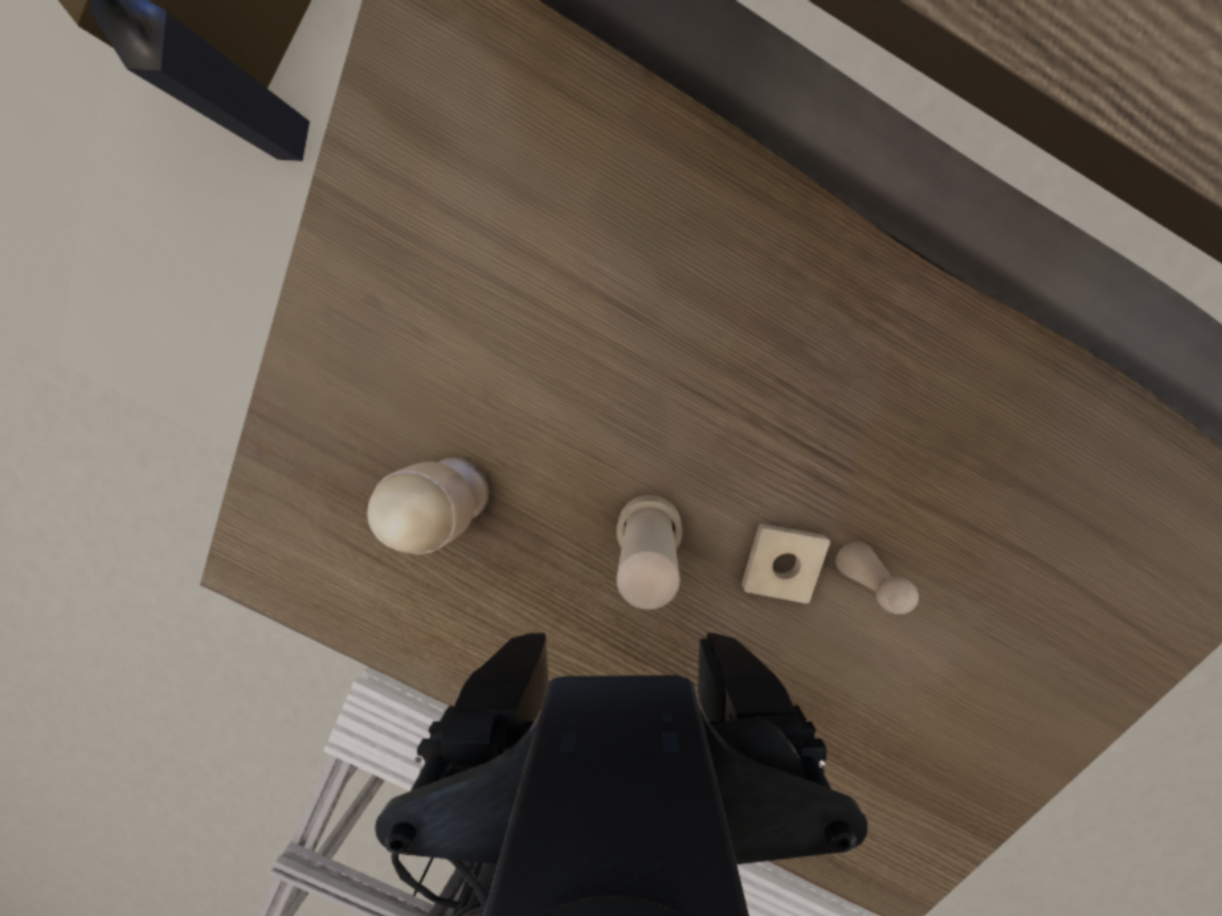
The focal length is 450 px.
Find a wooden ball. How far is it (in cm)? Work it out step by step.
Location: (420, 512)
Endpoints: (410, 473), (410, 552)
Span in pixels = 552 − 473 = 79 px
Physical span ≈ 4.1 cm
Distance = focal length × physical span / span in pixels = 450 × 4.1 / 79 = 23.4 cm
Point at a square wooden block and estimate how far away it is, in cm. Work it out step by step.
Location: (788, 543)
Endpoints: (749, 556), (820, 570)
Span in pixels = √((820 − 749)² + (570 − 556)²) = 72 px
Physical span ≈ 4.5 cm
Distance = focal length × physical span / span in pixels = 450 × 4.5 / 72 = 28.1 cm
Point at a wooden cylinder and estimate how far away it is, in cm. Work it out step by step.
Location: (638, 576)
Endpoints: (619, 557), (676, 557)
Span in pixels = 676 − 619 = 57 px
Physical span ≈ 2.7 cm
Distance = focal length × physical span / span in pixels = 450 × 2.7 / 57 = 21.3 cm
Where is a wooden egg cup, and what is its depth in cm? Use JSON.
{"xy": [466, 498], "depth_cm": 25.1}
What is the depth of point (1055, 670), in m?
0.305
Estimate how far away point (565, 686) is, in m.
0.084
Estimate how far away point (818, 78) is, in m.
0.228
